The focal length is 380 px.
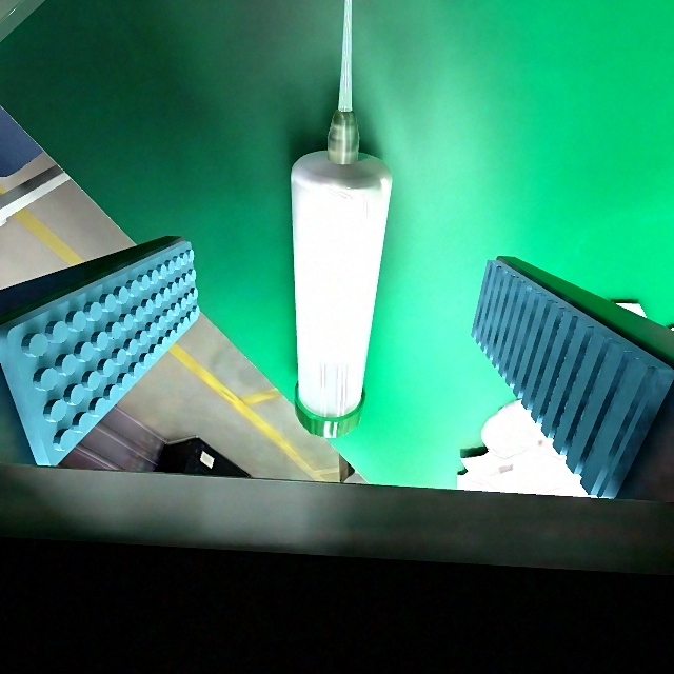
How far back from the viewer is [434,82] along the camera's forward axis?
0.513ft

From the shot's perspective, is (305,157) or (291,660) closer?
(291,660)

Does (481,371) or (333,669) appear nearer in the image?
(333,669)

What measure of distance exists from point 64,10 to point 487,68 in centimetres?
16.6

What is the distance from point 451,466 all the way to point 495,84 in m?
0.336

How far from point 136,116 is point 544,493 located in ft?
1.483

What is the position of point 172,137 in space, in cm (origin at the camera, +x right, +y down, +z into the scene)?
(-7.7, -9.3, 17.5)

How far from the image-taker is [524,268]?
88mm

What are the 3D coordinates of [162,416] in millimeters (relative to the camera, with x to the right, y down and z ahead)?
(-772, 352, 1667)

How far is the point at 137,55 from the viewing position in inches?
6.06

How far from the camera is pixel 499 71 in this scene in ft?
0.501

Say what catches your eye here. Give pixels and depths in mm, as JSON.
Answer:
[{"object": "white squeeze bottle", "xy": [322, 211], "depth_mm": 152}]

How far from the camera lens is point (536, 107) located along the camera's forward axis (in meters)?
0.161

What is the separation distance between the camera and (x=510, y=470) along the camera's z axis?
13.97 inches

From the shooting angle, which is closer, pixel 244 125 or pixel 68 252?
pixel 244 125

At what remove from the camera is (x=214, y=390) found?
151.5cm

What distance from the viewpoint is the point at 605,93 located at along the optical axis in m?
0.157

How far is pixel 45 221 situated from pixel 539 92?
1237mm
